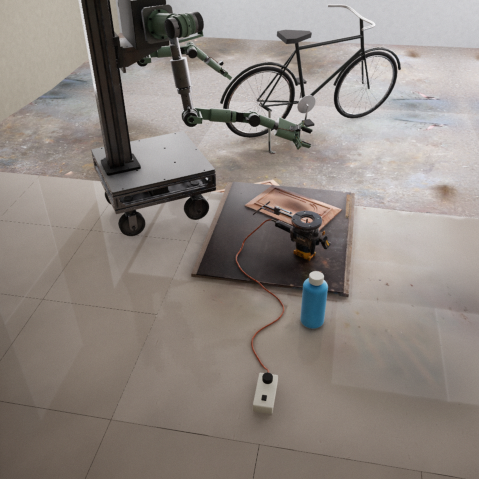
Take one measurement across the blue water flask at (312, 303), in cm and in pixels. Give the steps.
Real size ≈ 11.0 cm
Opposite edges: (301, 302), (325, 305)
Size in the image = √((325 − 301)² + (305 − 302)²) = 24 px
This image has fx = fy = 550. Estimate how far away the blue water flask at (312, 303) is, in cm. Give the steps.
Distance from the camera = focal length × real size ÷ size in the image = 550 × 11.0 ÷ 24 = 252.1 cm
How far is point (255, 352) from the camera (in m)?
2.443
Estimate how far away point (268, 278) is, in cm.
282.0
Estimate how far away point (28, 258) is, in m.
3.008
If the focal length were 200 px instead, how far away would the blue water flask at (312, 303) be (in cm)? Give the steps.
Distance from the camera = focal length × real size ÷ size in the image = 200 × 11.0 ÷ 24 = 91.7 cm
